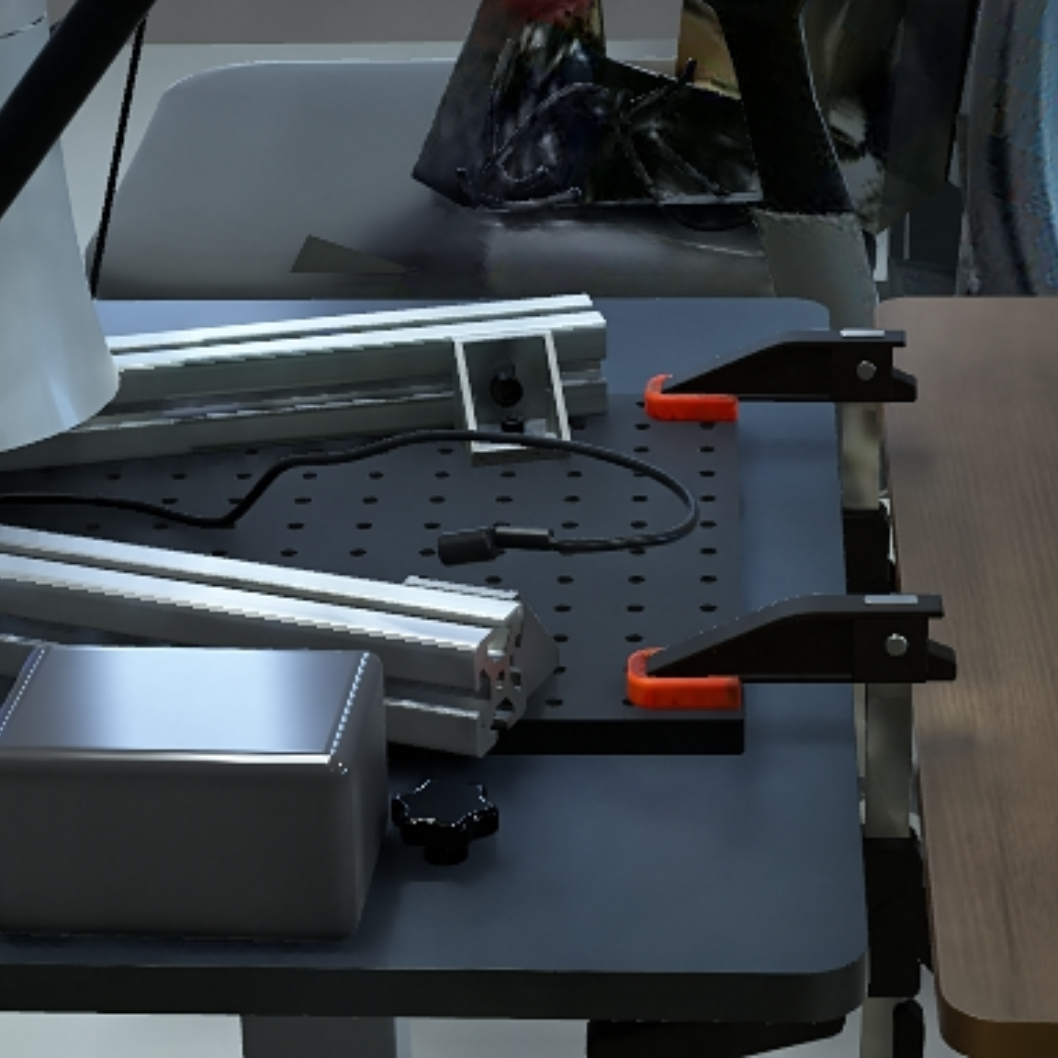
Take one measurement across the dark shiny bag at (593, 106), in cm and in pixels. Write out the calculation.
Physical span ≈ 12.3 cm
Opposite edges: (585, 203), (602, 8)
Span in pixels = √((602 - 585)² + (203 - 8)²) = 196 px
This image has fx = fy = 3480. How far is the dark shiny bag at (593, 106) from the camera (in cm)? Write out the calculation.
Distance = focal length × physical span / span in pixels = 3480 × 12.3 / 196 = 218.4 cm
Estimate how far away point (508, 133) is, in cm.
219.2
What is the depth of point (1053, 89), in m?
2.07
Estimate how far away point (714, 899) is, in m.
1.04
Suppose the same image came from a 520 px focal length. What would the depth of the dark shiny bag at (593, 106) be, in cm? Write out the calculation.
Distance = focal length × physical span / span in pixels = 520 × 12.3 / 196 = 32.6 cm
